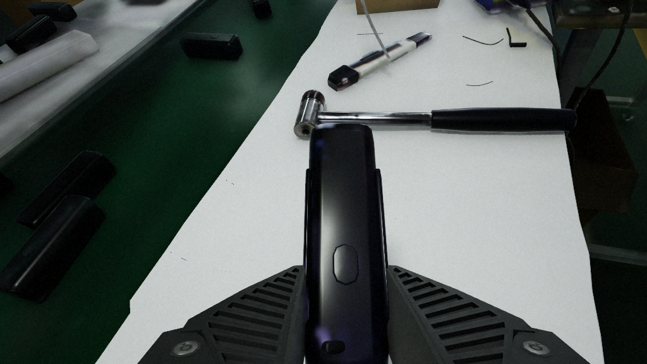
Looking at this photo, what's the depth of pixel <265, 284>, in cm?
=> ~9.6 cm
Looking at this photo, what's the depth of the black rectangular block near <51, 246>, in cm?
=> ~28.3 cm
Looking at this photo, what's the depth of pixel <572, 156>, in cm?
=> ~51.8 cm
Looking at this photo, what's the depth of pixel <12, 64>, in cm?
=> ~50.4 cm
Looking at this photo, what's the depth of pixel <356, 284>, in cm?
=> ~10.8 cm
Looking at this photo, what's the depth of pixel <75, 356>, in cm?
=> ~25.0 cm
